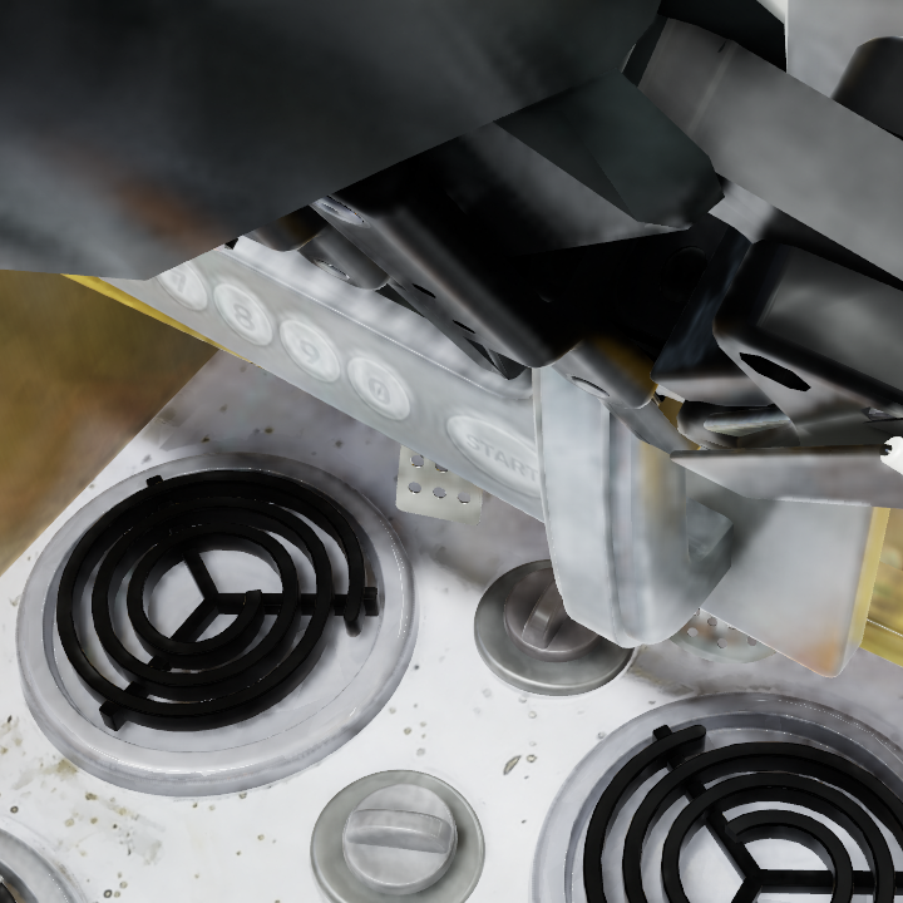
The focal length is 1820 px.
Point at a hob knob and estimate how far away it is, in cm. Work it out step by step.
Pixel: (378, 838)
Endpoints: (342, 839), (457, 839)
Size in the image = 457 - 342 = 115 px
True size: about 3.5 cm
Distance = focal length * true size / size in the image = 1820 * 3.5 / 115 = 55.4 cm
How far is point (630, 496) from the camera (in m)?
0.250
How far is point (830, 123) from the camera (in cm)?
13.0
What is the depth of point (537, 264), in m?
0.169
